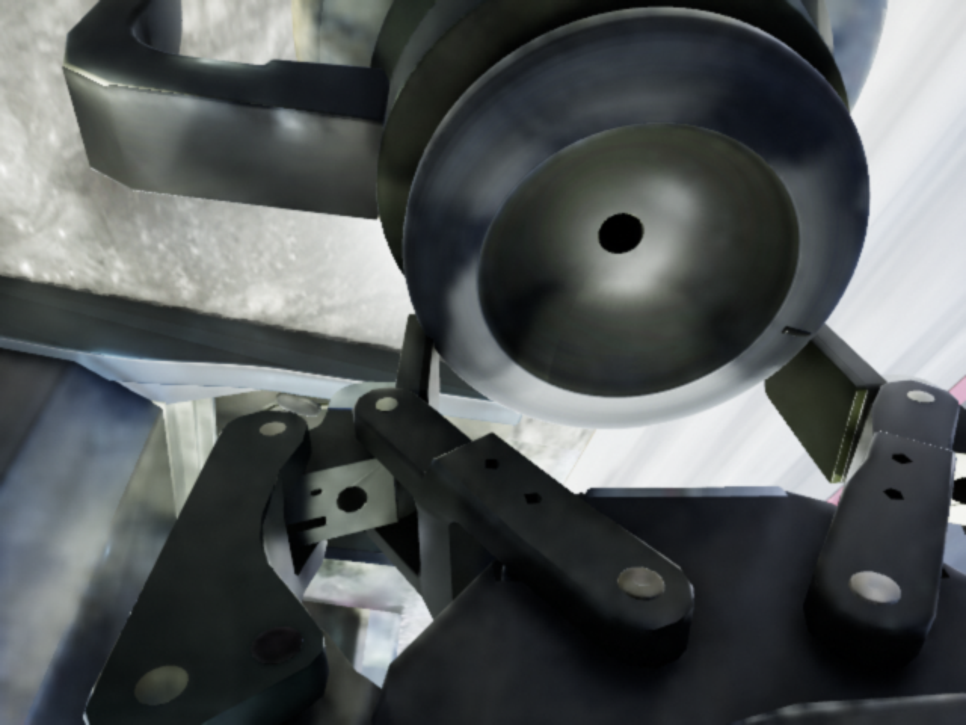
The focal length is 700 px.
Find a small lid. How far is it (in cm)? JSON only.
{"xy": [616, 299], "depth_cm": 15.6}
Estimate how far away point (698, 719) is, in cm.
7.1
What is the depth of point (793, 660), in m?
0.078
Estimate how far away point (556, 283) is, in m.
0.152
